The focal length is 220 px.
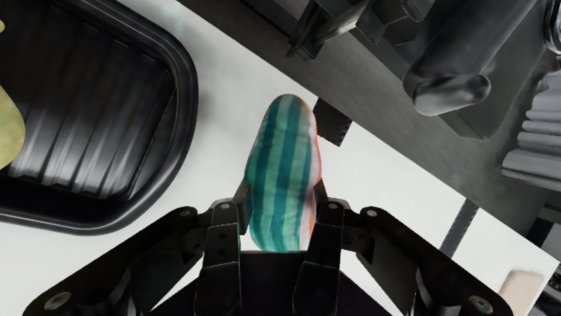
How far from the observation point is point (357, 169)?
0.839 ft

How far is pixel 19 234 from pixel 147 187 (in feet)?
0.342

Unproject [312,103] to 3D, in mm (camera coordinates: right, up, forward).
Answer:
(33, 55, 218)

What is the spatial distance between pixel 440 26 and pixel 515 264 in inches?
24.35

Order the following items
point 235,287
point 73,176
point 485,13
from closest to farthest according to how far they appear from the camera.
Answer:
point 235,287
point 485,13
point 73,176

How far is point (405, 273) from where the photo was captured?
78mm

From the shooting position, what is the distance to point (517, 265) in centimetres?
47.1

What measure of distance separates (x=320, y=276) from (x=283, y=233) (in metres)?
0.085

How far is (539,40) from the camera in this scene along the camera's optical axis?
8.00 inches

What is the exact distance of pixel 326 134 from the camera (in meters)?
0.231

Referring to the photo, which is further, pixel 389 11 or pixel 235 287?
pixel 389 11

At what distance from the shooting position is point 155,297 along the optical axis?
0.294 ft

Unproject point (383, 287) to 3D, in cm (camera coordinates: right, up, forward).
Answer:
(4.5, -5.6, 9.1)

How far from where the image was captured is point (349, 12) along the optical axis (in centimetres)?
13.5

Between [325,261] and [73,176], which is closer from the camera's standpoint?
[325,261]

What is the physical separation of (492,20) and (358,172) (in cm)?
17.0

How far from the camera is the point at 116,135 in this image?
17.3cm

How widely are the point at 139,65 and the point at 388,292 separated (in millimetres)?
209

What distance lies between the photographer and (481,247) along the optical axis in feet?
1.300

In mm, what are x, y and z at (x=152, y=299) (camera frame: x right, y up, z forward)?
(-50, -56, 89)

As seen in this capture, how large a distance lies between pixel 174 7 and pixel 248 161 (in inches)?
5.05

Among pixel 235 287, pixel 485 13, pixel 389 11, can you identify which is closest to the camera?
pixel 235 287

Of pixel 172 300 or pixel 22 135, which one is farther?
pixel 22 135
